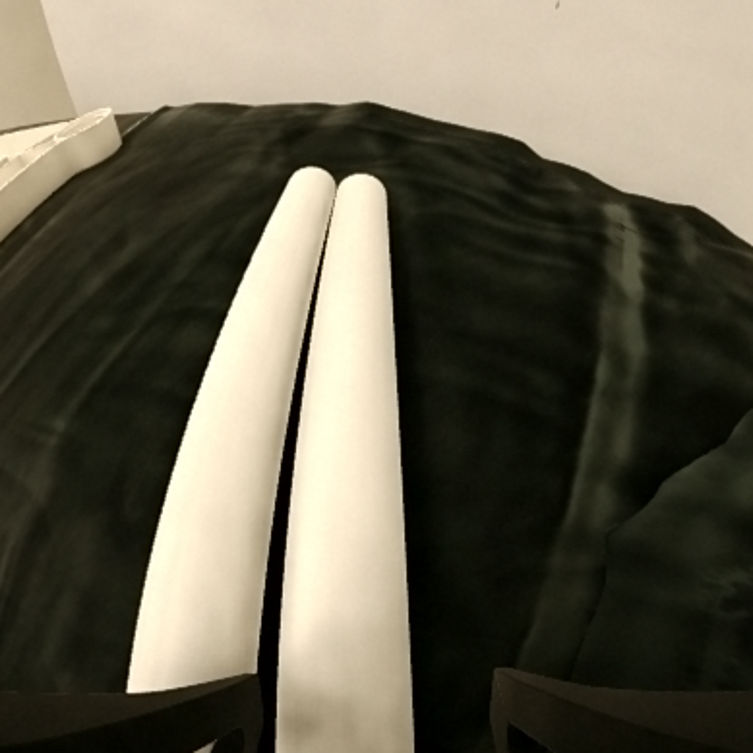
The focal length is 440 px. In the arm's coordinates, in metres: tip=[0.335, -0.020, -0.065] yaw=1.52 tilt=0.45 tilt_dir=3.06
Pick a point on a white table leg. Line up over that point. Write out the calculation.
White table leg: at (347, 413)
Going straight down, the gripper lands at: (375, 699)
Offset right in the picture ≈ -0.009 m
Offset up in the picture ≈ 0.077 m
Picture right, in the arm's axes = (cos(yaw), sin(yaw)) = (cos(1.52), sin(1.52)) = (0.051, 0.999)
Picture up, in the arm's axes = (-sin(yaw), cos(yaw)) = (-0.999, 0.051)
Move = offset right * picture right + offset up * picture up = -0.009 * (0.051, 0.999) + 0.077 * (-0.999, 0.051) = (-0.077, -0.005) m
Goal = tip + move = (0.335, -0.020) + (-0.077, -0.005) = (0.258, -0.025) m
Length of the move = sqrt((-0.077)^2 + (-0.005)^2) = 0.077 m
Lined up before moving (within 0.02 m)? 0.077 >= 0.02, so no
